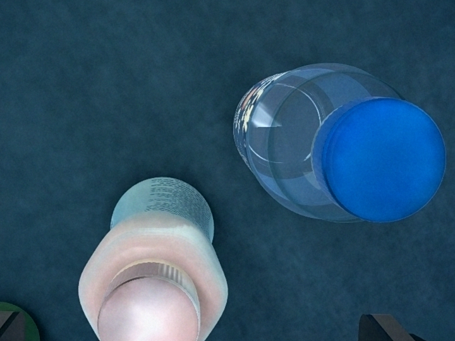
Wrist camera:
Measured at the fingertips, my distance to point (414, 283) is 11.4 in.
Looking through the camera, point (399, 151) is about 6.9 in away.
Measured left/right from the fingertips, point (399, 151) sits 2.5 in right.
